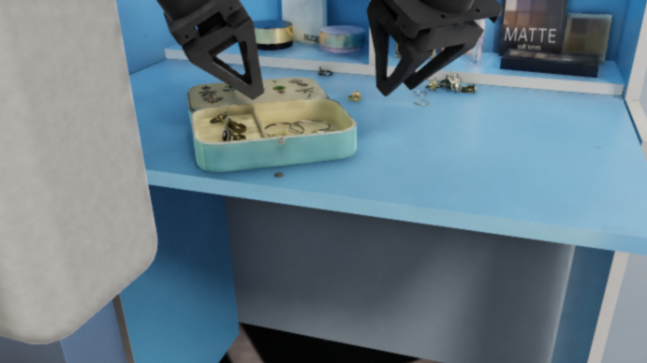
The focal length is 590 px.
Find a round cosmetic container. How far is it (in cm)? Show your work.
Location: (348, 39)
Endpoints: (320, 36), (366, 36)
Size in pixels = 366 - 320 = 46 px
Actual size ~ 7.1 cm
Depth = focal length * actual size / size in pixels = 590 * 7.1 / 46 = 91.1 cm
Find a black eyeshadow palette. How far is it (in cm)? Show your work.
Location: (518, 63)
Endpoints: (500, 58), (599, 66)
Size in pixels = sqrt((599 - 500)**2 + (66 - 58)**2) = 99 px
Actual size ~ 13.1 cm
Depth = focal length * actual size / size in pixels = 590 * 13.1 / 99 = 78.1 cm
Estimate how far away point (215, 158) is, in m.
0.551
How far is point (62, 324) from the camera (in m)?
0.261
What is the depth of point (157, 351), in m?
1.046
